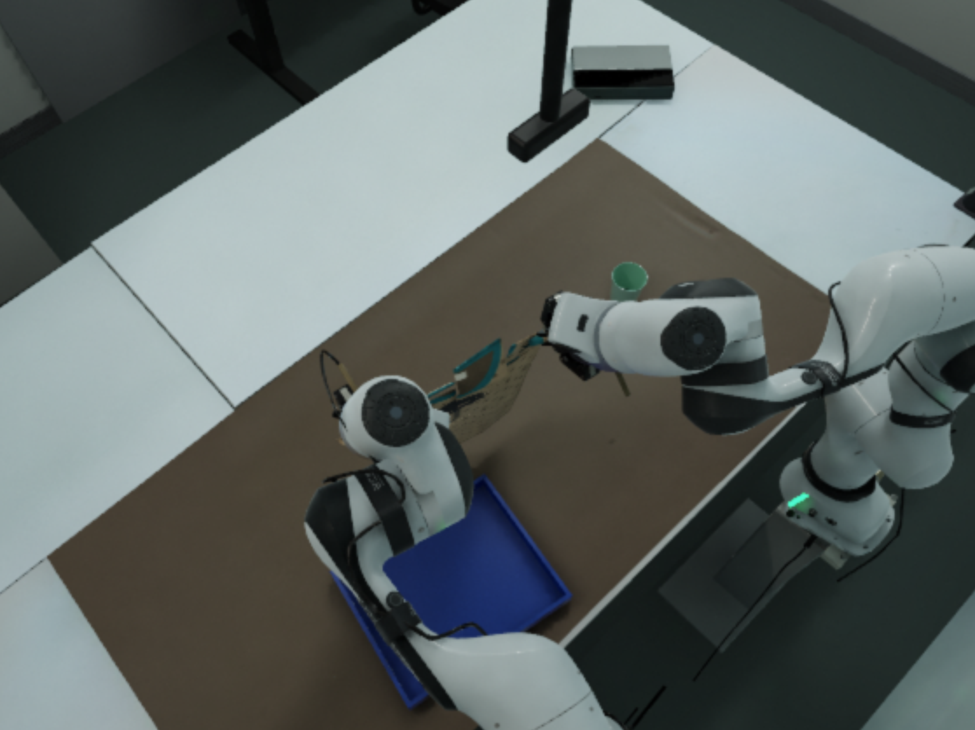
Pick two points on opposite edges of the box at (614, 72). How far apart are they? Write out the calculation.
Real size ≈ 26.2 cm
Opposite edges: (571, 72), (672, 72)
Size in the image = 672 − 571 = 101 px
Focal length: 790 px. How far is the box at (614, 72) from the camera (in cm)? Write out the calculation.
Depth = focal length × real size ÷ size in the image = 790 × 26.2 ÷ 101 = 204.9 cm
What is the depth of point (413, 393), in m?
0.795
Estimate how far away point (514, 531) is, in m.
1.546
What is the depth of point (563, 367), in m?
1.716
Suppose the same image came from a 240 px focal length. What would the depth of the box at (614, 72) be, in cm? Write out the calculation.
Depth = focal length × real size ÷ size in the image = 240 × 26.2 ÷ 101 = 62.3 cm
